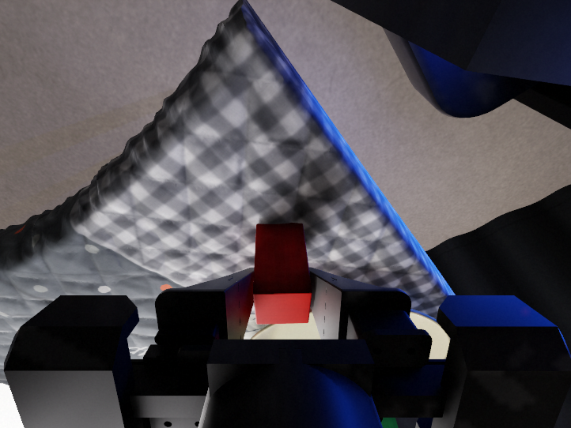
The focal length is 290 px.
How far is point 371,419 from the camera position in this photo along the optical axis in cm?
7.7

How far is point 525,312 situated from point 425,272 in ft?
0.45

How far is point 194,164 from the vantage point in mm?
166

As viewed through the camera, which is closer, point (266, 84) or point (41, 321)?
point (41, 321)

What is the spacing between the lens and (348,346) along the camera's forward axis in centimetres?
9.0

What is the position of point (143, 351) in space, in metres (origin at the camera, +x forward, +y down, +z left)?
(0.310, 0.150, 0.156)

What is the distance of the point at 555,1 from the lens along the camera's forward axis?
4.99 inches

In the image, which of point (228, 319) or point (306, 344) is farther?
point (228, 319)

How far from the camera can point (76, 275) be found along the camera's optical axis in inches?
8.68

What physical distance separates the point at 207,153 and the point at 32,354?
11.3 centimetres

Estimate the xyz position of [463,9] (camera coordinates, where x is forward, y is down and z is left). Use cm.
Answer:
(14.8, -10.2, -8.8)

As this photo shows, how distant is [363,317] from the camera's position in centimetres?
11.5

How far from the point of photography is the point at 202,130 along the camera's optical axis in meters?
0.15

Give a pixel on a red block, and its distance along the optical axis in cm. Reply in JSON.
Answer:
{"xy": [273, 287], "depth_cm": 15.7}

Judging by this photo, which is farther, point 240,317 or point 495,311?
point 240,317

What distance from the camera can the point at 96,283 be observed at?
0.752 ft

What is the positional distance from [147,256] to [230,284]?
11.6 centimetres
